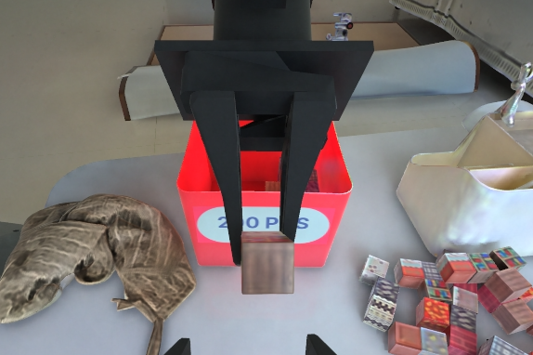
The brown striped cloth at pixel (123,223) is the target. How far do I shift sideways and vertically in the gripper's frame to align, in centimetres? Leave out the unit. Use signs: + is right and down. -13.4, +5.0
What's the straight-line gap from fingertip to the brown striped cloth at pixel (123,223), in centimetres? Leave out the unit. 27.2
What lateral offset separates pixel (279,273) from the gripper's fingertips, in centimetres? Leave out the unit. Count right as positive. +1.2
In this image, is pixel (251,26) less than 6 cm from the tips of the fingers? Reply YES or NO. NO
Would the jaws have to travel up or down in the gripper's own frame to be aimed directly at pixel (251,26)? up
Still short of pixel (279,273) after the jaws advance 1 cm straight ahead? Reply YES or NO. YES
